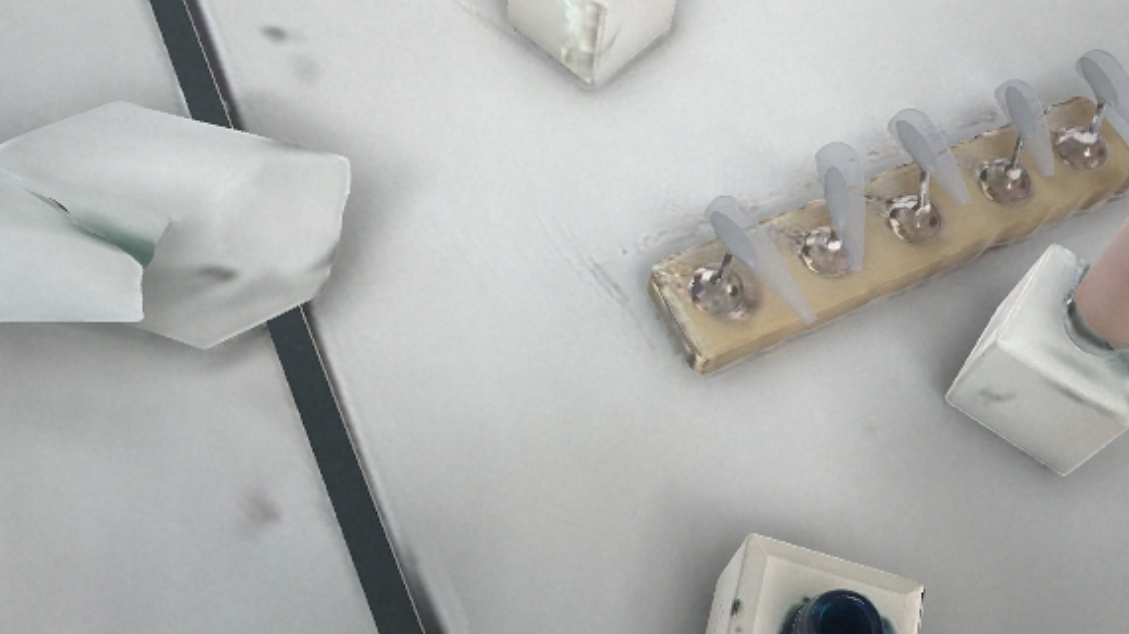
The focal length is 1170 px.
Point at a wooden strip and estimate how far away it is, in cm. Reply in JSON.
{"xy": [1003, 168], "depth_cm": 24.7}
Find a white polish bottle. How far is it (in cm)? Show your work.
Position in the image: (594, 0)
Endpoints: (508, 4), (674, 4)
Apparent size = 674 - 508 = 166 px
Physical size ≈ 3.7 cm
Distance from the camera = focal length × physical size / apparent size = 1170 × 3.7 / 166 = 26.1 cm
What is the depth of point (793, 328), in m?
0.233
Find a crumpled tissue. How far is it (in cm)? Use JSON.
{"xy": [182, 220], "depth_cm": 20.8}
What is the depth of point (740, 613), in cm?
18.1
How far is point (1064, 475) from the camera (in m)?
0.228
